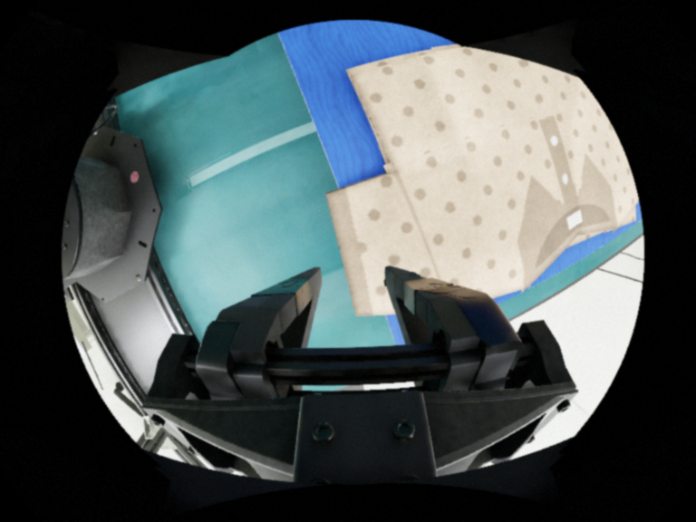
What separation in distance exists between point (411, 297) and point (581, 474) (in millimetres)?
111

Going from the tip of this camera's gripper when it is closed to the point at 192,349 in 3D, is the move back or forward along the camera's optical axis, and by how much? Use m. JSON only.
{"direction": "back", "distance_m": 0.076}

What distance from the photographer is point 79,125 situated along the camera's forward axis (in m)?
0.009

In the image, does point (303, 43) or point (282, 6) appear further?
point (303, 43)

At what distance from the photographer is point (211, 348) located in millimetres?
83

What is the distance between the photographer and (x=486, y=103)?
177 millimetres

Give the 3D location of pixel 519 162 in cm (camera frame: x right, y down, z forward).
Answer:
(14.0, -8.0, 18.8)

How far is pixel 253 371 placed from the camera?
8.3cm

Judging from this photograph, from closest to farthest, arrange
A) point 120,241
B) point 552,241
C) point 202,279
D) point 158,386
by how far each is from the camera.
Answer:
point 158,386 < point 552,241 < point 120,241 < point 202,279

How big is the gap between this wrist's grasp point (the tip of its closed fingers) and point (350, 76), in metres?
0.14

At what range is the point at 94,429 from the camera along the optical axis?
0.009m

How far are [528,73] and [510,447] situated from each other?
27.2 centimetres

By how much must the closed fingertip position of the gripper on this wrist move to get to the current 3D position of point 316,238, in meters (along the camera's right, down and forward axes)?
(-0.038, -0.030, 0.127)

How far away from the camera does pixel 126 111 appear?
24.6 centimetres

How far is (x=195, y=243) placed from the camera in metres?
0.29

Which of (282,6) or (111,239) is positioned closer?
(282,6)

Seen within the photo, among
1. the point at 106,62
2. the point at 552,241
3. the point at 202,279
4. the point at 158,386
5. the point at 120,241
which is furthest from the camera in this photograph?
the point at 202,279

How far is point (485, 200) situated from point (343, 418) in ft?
0.64

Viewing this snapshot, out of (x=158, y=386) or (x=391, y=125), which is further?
(x=391, y=125)

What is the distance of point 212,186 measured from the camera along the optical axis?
27.6cm

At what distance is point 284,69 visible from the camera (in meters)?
0.25

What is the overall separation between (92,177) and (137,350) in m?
0.26

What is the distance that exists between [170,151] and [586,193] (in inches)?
17.69

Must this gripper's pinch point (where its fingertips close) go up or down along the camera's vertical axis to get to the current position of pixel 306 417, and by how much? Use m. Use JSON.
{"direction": "down", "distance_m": 0.027}

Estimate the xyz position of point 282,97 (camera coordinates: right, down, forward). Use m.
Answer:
(-0.071, -0.177, 0.260)

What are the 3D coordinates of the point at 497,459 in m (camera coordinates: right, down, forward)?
(0.049, 0.066, 0.067)

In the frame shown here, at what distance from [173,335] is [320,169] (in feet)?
0.75
